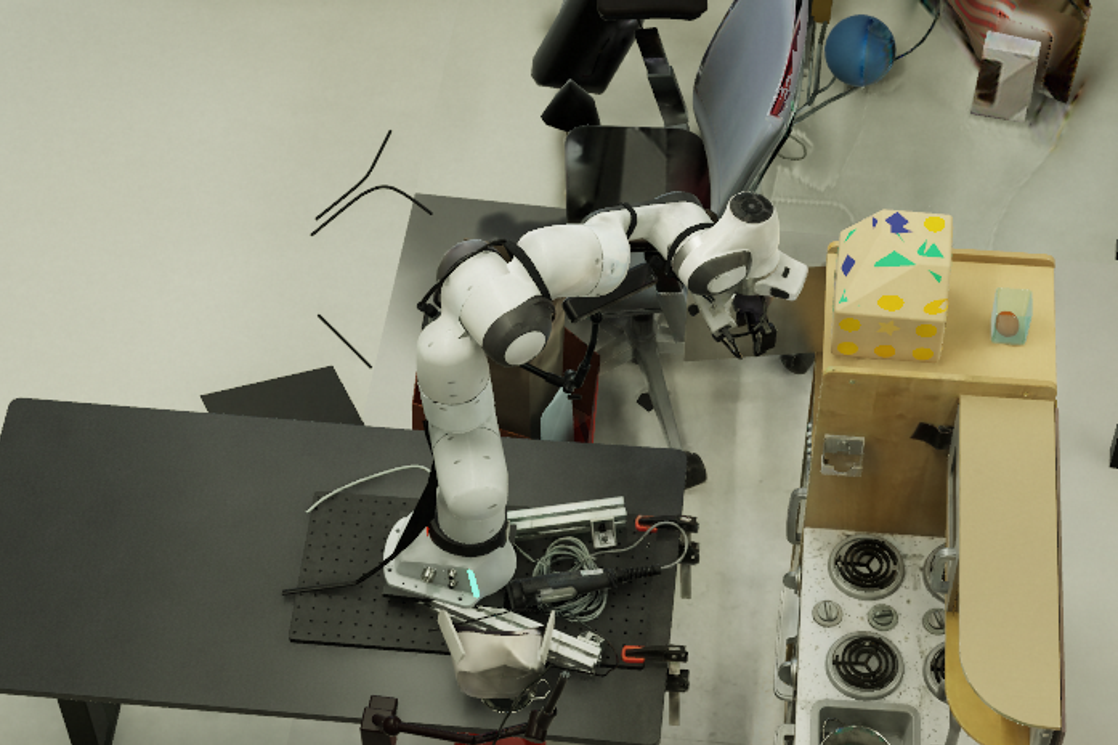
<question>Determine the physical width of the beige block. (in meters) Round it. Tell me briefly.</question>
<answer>Somewhere near 0.2 m.</answer>
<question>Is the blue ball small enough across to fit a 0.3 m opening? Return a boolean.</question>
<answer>True</answer>
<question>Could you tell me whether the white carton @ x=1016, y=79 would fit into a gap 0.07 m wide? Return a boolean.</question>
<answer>False</answer>
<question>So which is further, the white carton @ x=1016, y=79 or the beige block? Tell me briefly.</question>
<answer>The white carton is the farther one.</answer>
